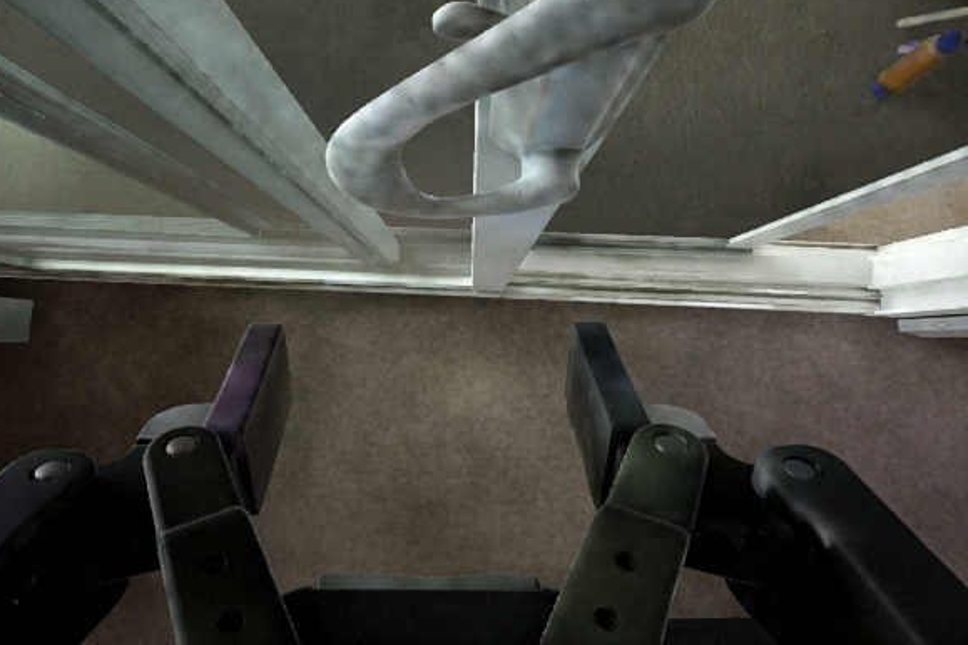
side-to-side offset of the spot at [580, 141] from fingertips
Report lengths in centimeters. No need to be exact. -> Right 6 centimeters.
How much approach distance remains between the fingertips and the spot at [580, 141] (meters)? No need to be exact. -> ~0.11 meters.
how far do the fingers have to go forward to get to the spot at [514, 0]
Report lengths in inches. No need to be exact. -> ~2 inches.
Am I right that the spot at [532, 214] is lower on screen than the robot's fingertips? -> No.
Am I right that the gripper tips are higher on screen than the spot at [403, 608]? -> Yes.
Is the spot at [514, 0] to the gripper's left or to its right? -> Right.
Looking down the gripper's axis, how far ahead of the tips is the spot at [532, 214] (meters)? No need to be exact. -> ~0.30 meters.
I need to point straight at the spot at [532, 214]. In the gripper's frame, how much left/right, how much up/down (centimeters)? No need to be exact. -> Right 7 centimeters, down 8 centimeters.
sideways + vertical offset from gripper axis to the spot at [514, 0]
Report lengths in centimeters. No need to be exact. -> Right 2 centimeters, up 7 centimeters.
